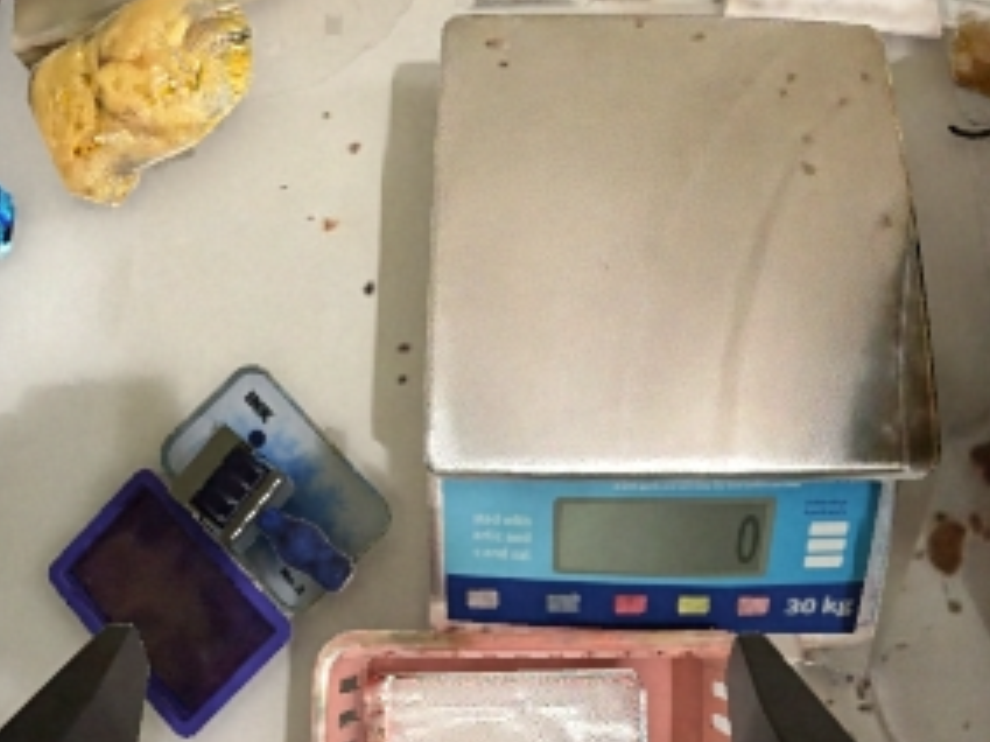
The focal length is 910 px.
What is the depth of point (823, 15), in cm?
45.1
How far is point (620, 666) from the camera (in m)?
0.38
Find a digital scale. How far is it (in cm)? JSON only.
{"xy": [578, 439], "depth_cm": 32.1}
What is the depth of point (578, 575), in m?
0.34
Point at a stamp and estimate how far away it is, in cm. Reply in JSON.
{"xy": [204, 491], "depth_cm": 38.2}
